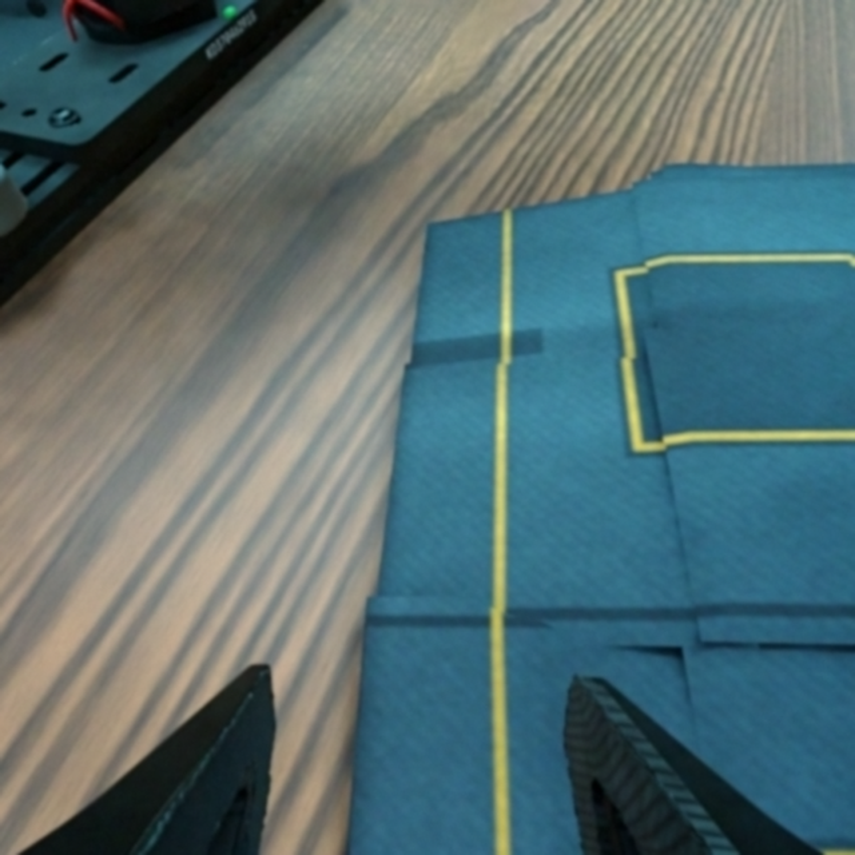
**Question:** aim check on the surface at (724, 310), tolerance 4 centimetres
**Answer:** no

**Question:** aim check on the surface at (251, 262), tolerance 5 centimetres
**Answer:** no

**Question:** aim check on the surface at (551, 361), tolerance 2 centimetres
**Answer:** no

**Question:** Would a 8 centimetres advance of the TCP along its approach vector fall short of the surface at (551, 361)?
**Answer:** yes

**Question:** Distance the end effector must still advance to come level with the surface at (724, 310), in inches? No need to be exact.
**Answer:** About 4 inches.

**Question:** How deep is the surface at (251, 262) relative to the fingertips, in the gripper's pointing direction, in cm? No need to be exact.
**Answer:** Close to 16 centimetres.

